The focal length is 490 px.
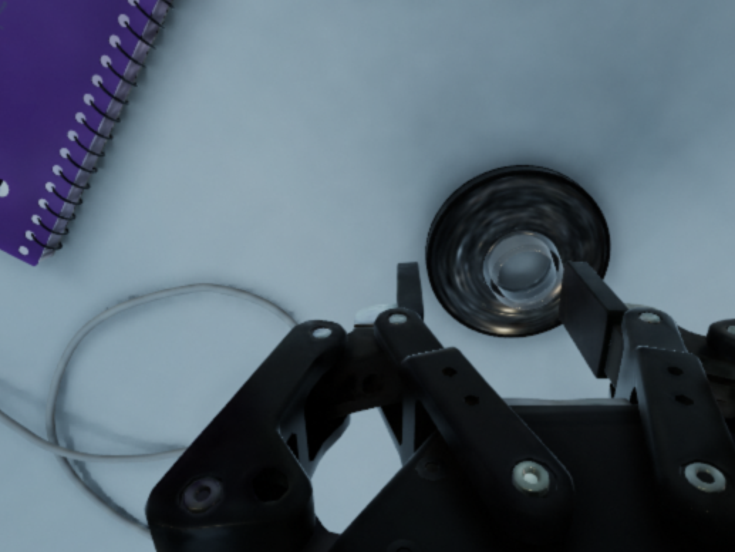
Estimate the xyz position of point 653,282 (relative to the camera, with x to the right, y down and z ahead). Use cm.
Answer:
(12.7, 0.3, 20.8)

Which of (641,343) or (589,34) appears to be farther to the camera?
(589,34)

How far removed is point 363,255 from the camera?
8.41 inches

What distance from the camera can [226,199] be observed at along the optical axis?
20.7 cm

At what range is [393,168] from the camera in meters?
0.196

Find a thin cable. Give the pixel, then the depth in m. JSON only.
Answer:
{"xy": [253, 298], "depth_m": 0.223}

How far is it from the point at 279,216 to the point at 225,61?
0.063 metres

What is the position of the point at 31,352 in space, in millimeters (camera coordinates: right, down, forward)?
(-161, 36, 249)

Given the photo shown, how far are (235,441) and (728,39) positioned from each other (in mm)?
208

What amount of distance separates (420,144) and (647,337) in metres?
0.114

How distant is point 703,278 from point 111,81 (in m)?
0.251

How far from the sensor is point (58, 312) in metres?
0.238

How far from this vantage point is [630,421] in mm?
90

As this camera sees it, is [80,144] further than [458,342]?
No

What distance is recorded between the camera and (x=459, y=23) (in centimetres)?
17.1

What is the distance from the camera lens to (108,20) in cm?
17.0

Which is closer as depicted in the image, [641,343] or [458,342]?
[641,343]

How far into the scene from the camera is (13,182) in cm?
19.8
